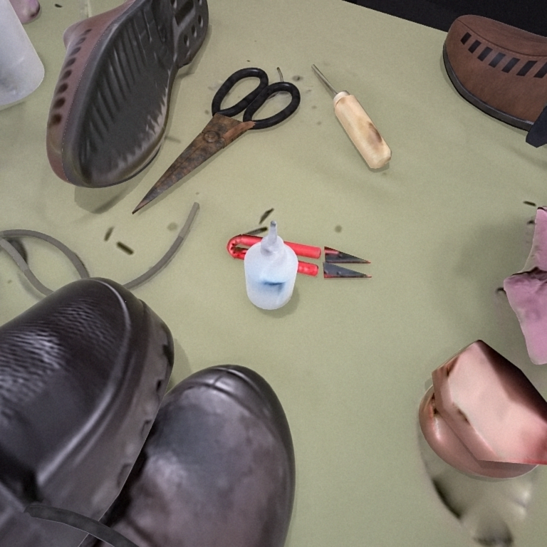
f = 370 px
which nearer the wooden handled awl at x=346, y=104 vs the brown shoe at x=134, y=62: the brown shoe
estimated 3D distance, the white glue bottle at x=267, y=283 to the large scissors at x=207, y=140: 173 millimetres
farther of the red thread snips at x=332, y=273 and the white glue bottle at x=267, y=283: the red thread snips
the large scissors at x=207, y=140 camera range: 336 millimetres
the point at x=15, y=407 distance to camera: 128 millimetres
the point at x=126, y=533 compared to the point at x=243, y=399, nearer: the point at x=126, y=533
